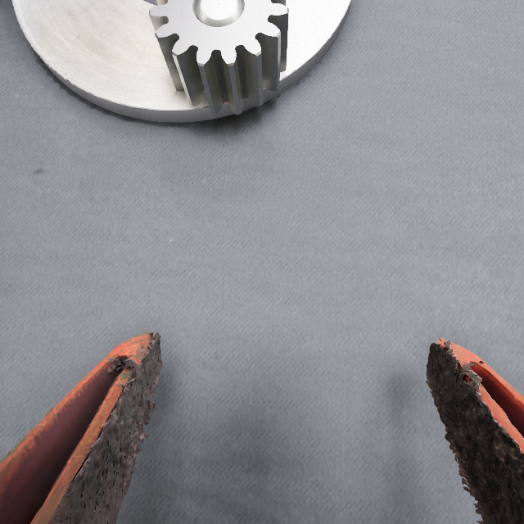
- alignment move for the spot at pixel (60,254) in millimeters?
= 79 to the left; 10 up
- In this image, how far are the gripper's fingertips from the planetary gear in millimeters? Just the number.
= 96
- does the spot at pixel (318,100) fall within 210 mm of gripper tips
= Yes.
